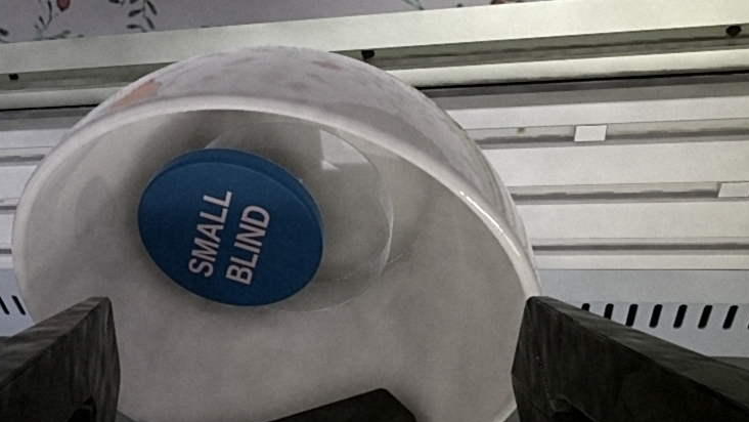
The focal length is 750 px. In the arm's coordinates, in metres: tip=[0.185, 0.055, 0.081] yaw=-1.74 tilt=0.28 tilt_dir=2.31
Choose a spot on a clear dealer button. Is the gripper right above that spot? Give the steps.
Clear dealer button: at (360, 187)
Going straight down, the gripper lands at: (361, 81)
Error right in the picture ~ 0.002 m
Error up in the picture ~ -0.031 m
Picture right, in the arm's axes = (cos(yaw), sin(yaw)) = (cos(-1.74), sin(-1.74)) = (-0.168, -0.986)
Picture up, in the arm's axes = (-sin(yaw), cos(yaw)) = (0.986, -0.168)
Move = error right * picture right + error up * picture up = 0.002 * (-0.168, -0.986) + (-0.031) * (0.986, -0.168) = (-0.031, 0.003) m
Goal = tip + move = (0.185, 0.055) + (-0.031, 0.003) = (0.154, 0.058) m
Length of the move = sqrt((-0.031)**2 + 0.003**2) = 0.031 m
Lined up (within 0.02 m)? 0.031 >= 0.02, so no
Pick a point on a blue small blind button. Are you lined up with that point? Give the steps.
Blue small blind button: at (266, 253)
Going straight down, the gripper lands at: (361, 81)
Error right in the picture ~ -0.020 m
Error up in the picture ~ -0.051 m
Picture right, in the arm's axes = (cos(yaw), sin(yaw)) = (cos(-1.74), sin(-1.74)) = (-0.168, -0.986)
Picture up, in the arm's axes = (-sin(yaw), cos(yaw)) = (0.986, -0.168)
Move = error right * picture right + error up * picture up = -0.020 * (-0.168, -0.986) + (-0.051) * (0.986, -0.168) = (-0.047, 0.028) m
Goal = tip + move = (0.185, 0.055) + (-0.047, 0.028) = (0.138, 0.083) m
Length of the move = sqrt((-0.047)**2 + 0.028**2) = 0.055 m
Lined up (within 0.02 m)? 0.055 >= 0.02, so no
